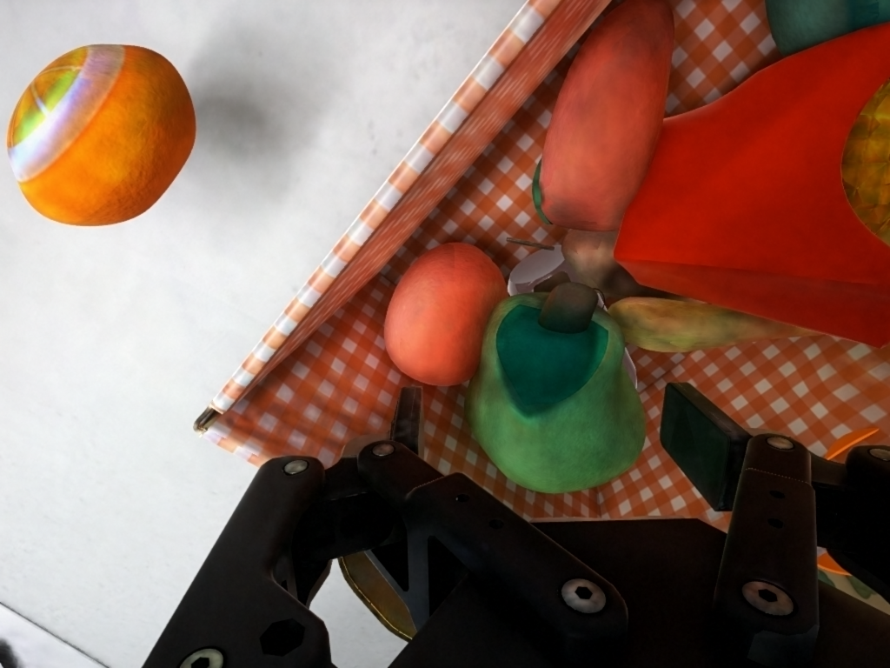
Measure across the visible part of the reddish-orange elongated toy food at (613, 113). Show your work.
Physical size ≈ 3.1 cm
Edge pixels: (558, 97), (661, 128)
Size in the image = √((661 − 558)² + (128 − 97)²) = 108 px
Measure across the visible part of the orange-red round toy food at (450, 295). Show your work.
Physical size ≈ 5.4 cm
Edge pixels: (414, 379), (472, 245)
Size in the image = √((472 − 414)² + (379 − 245)²) = 146 px
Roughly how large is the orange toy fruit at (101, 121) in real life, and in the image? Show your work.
Physical size ≈ 4.6 cm
Edge pixels: (101, 44), (101, 225)
Size in the image = 225 − 44 = 181 px
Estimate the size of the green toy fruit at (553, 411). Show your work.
Physical size ≈ 7.2 cm
Edge pixels: (522, 293), (575, 491)
Size in the image = √((575 − 522)² + (491 − 293)²) = 205 px
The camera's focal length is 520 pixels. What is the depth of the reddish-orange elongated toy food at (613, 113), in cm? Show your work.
Depth = focal length × physical size / size in the image = 520 × 3.1 / 108 = 14.9 cm
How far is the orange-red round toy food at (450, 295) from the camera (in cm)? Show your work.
Depth = focal length × physical size / size in the image = 520 × 5.4 / 146 = 19.2 cm
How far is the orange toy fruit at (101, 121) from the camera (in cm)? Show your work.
Depth = focal length × physical size / size in the image = 520 × 4.6 / 181 = 13.2 cm
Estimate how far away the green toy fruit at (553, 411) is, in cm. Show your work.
Depth = focal length × physical size / size in the image = 520 × 7.2 / 205 = 18.3 cm
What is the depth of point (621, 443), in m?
0.180
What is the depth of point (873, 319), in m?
0.125
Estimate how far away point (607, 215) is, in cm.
16.1
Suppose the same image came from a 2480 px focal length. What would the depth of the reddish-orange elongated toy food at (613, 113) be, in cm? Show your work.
Depth = focal length × physical size / size in the image = 2480 × 3.1 / 108 = 71.2 cm
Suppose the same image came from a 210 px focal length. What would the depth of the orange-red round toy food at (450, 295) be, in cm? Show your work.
Depth = focal length × physical size / size in the image = 210 × 5.4 / 146 = 7.8 cm
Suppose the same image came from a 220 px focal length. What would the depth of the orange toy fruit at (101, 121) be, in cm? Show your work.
Depth = focal length × physical size / size in the image = 220 × 4.6 / 181 = 5.6 cm
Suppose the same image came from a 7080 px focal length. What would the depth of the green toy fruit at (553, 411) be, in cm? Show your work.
Depth = focal length × physical size / size in the image = 7080 × 7.2 / 205 = 248.7 cm
